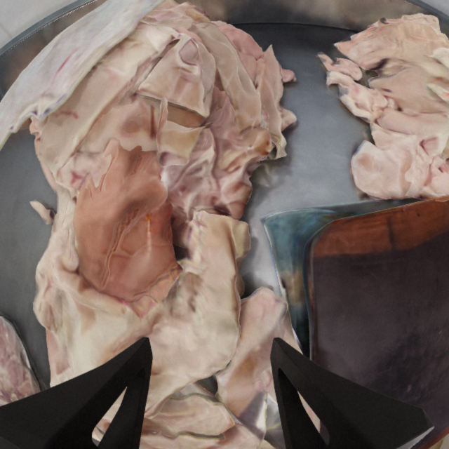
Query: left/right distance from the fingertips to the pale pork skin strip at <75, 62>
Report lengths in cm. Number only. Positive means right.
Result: -9.9
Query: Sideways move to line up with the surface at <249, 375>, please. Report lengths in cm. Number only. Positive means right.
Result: 3.2
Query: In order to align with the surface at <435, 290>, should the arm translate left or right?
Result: right
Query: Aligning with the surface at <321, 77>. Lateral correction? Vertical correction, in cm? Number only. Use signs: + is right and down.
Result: (14.9, -21.2)
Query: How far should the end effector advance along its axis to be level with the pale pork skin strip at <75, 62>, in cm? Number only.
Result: 6.5
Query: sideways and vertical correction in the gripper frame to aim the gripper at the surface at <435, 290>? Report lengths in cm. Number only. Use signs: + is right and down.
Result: (23.5, 3.0)
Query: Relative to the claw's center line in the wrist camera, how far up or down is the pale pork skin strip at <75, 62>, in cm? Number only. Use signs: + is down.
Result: -16.6
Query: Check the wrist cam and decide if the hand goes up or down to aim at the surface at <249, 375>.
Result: down
